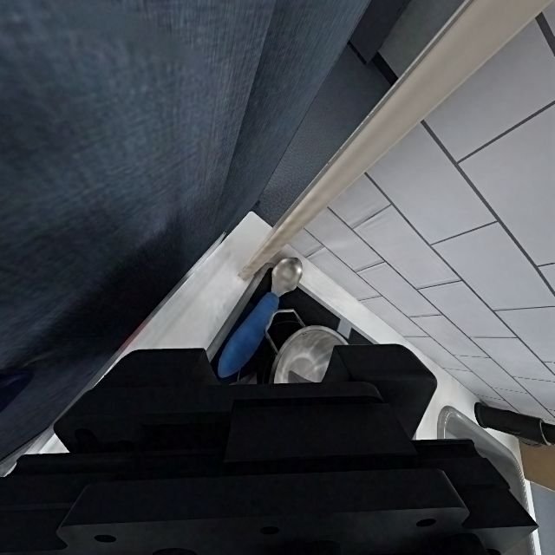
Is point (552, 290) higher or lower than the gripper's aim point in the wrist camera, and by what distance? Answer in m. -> up 0.069
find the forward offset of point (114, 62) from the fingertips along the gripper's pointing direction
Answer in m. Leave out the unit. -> 0.021
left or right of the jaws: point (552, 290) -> right
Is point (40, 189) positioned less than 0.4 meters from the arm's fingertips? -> yep
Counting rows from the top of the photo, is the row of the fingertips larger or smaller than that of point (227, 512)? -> smaller
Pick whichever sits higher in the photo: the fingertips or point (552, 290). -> point (552, 290)
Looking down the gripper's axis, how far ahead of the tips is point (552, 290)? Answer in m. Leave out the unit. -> 0.009
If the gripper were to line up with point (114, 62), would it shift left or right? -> left
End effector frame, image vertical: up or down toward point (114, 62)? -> up
